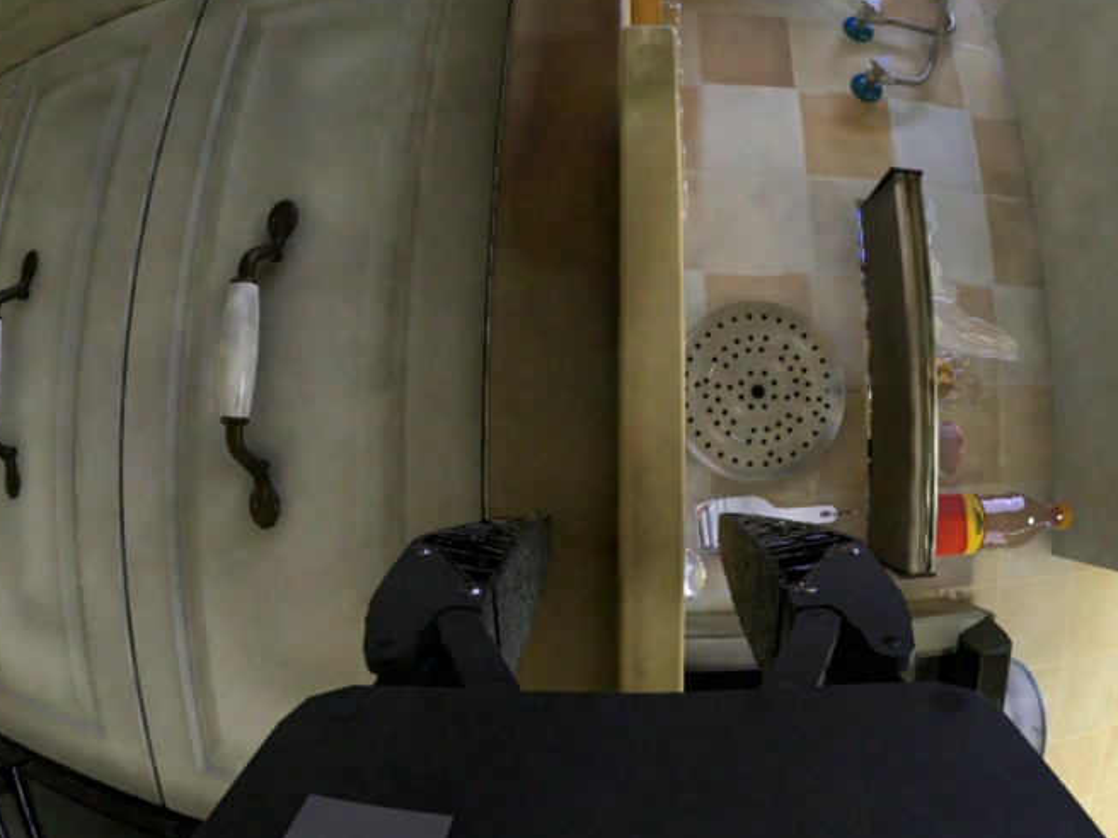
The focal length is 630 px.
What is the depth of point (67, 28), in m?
0.273
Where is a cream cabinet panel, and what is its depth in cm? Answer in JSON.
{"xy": [70, 314], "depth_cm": 25.8}
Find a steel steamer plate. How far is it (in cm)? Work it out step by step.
Position in the image: (738, 399)
Opposite edges: (765, 301), (765, 483)
Span in pixels = 483 - 301 = 182 px
Real span ≈ 23.3 cm
Depth = focal length * real span / span in pixels = 630 * 23.3 / 182 = 80.7 cm
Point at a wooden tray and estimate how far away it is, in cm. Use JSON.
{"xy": [643, 2], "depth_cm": 58.9}
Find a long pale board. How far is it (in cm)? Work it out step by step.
Position in the image: (660, 198)
Opposite edges: (620, 359), (685, 359)
Span in pixels = 685 - 620 = 65 px
Real span ≈ 1.6 cm
Depth = focal length * real span / span in pixels = 630 * 1.6 / 65 = 15.5 cm
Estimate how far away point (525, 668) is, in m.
0.217
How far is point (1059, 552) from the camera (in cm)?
79.5
